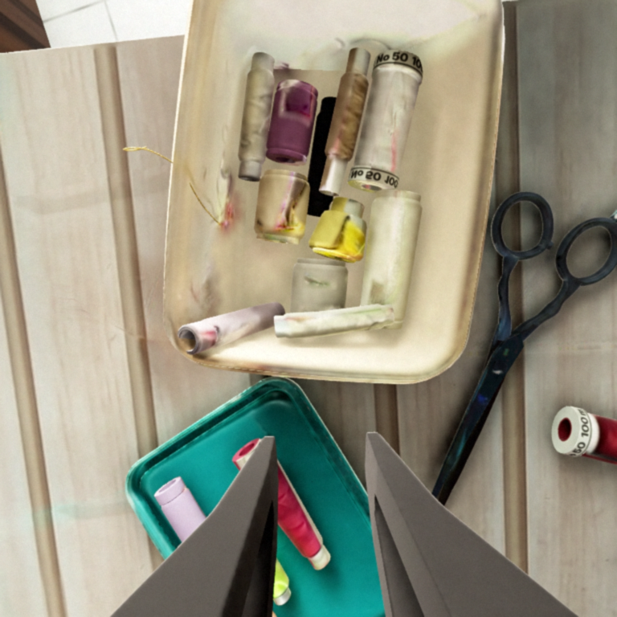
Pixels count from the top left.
Q1. how long is the slender pale thread spool at pixel (x=375, y=318)
A) 4.5 cm
B) 2.5 cm
A1. A)

Q2. Please estimate the real-world length of the brown thread spool at pixel (x=345, y=112), taking its longest visible dimension.
A) 8.8 cm
B) 13.7 cm
C) 3.6 cm
D) 5.6 cm
A2. D)

Q3. Let's figure out how wide the brown thread spool at pixel (x=345, y=112) is.
A3. 1.1 cm

Q4. Tell me the distance between the brown thread spool at pixel (x=345, y=112) and the red thread spool at pixel (x=572, y=426).
A) 15.7 cm
B) 130.0 cm
C) 31.8 cm
D) 64.3 cm
A4. A)

Q5. Edge to edge, how wide is the large white thread spool at pixel (x=390, y=97)?
A) 0.8 cm
B) 4.0 cm
C) 1.8 cm
A5. C)

Q6. How wide do my fingers need to spread to hold the beige thread spool at pixel (x=280, y=204)?
A) 2.0 cm
B) 4.5 cm
A6. A)

Q7. Any idea how far the beige thread spool at pixel (x=280, y=204) is from the cream thread spool at pixel (x=391, y=263)?
A) 3.4 cm
B) 2.4 cm
C) 4.9 cm
D) 1.7 cm
A7. C)

